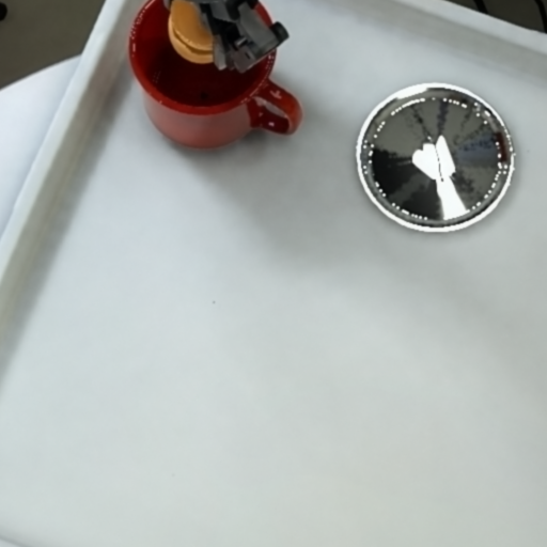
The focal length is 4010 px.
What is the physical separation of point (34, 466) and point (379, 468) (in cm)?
21.4

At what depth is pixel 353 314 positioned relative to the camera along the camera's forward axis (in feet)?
8.256

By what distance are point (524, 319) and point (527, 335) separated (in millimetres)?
11

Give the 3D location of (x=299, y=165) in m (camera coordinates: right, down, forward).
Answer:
(0.017, -0.069, 2.549)

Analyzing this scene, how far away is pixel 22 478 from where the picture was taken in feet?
8.138

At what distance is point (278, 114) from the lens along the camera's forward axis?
8.335 feet

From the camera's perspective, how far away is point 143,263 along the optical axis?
2527 millimetres

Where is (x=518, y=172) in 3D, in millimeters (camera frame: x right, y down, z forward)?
(156, -64, 2548)

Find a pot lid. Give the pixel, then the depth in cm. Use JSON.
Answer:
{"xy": [408, 166], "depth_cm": 254.6}

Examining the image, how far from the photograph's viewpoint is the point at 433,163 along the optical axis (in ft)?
8.352

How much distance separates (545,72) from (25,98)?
1.094 feet

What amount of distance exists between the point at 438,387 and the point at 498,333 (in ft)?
0.169

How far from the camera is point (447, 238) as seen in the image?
2.533 meters

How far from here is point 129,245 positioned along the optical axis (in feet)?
8.304

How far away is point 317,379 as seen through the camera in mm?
2502
